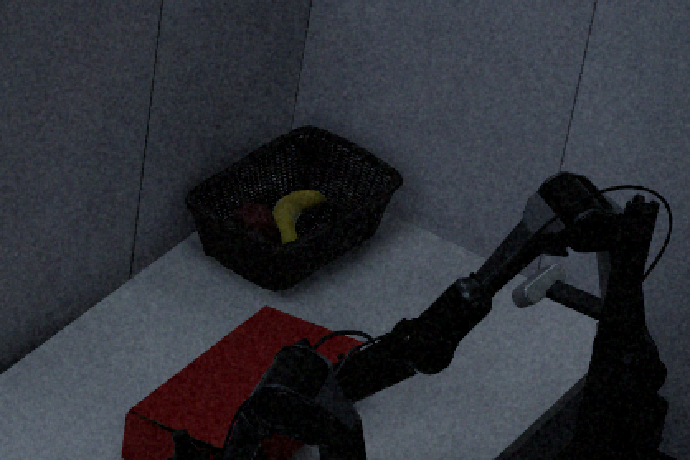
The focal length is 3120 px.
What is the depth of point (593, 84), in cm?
424.3
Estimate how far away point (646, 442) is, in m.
4.048
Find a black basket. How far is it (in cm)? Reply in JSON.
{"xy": [236, 243], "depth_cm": 432.3}
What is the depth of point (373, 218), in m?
4.440
